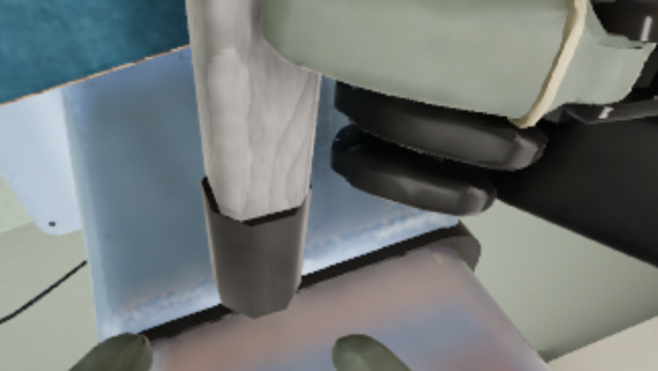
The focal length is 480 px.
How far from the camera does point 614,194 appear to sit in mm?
123

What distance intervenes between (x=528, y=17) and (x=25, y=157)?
32.40 inches

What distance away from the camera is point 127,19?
5.79 inches

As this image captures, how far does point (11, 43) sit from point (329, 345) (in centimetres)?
17.6

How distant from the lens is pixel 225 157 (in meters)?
0.104

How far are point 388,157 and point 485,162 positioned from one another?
2.7 centimetres

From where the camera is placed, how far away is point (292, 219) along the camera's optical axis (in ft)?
0.404

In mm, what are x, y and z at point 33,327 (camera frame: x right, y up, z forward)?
(-917, -437, 1342)

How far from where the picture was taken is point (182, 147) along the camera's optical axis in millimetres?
307

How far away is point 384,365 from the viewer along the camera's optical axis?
4.15 inches

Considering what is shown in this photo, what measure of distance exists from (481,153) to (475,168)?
25 mm

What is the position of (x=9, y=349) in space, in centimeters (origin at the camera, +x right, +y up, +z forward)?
(-101.6, -51.9, 136.0)

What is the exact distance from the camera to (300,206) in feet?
0.411

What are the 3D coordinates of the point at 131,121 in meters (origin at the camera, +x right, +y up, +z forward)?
(-0.143, 0.046, 0.327)

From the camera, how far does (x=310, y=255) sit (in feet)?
0.824

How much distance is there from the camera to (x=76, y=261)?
4.093 ft
